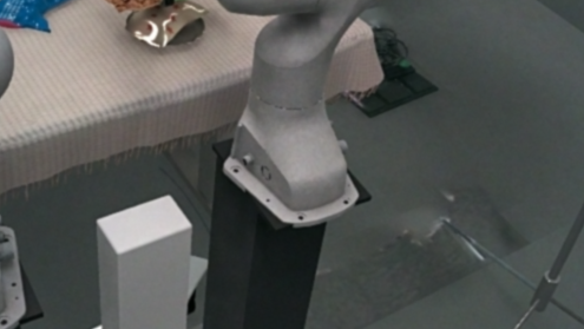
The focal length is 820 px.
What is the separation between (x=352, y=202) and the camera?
123.3 cm

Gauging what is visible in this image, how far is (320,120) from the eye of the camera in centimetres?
120.7

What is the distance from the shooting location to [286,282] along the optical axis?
142.4cm

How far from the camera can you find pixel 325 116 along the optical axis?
1220 mm

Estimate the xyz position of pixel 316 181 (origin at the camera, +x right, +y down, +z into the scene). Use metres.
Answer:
(0.037, 0.024, 1.185)

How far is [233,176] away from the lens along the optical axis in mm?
1245

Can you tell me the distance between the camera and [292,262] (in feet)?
4.569

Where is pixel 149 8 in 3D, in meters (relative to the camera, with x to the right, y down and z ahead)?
(-0.258, -0.283, 1.497)

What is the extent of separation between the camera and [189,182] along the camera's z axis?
7.179 feet

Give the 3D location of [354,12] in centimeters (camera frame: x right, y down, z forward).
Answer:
(8.4, -20.4, 109.1)

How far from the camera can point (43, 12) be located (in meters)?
1.500

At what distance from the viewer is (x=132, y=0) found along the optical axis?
1.404 m
